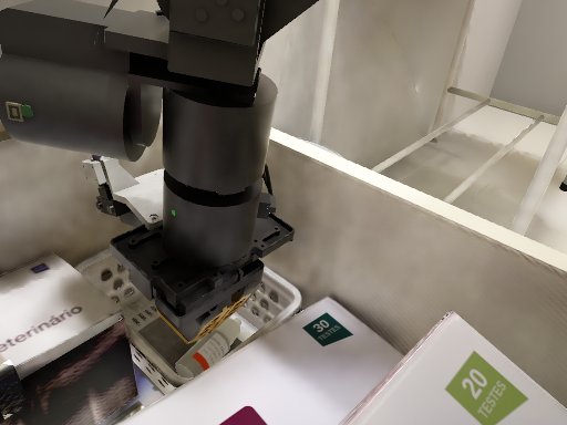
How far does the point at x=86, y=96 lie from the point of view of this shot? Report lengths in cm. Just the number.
20.4
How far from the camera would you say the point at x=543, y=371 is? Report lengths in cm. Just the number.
25.0
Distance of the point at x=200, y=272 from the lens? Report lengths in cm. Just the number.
26.2
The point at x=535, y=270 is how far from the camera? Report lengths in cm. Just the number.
23.1
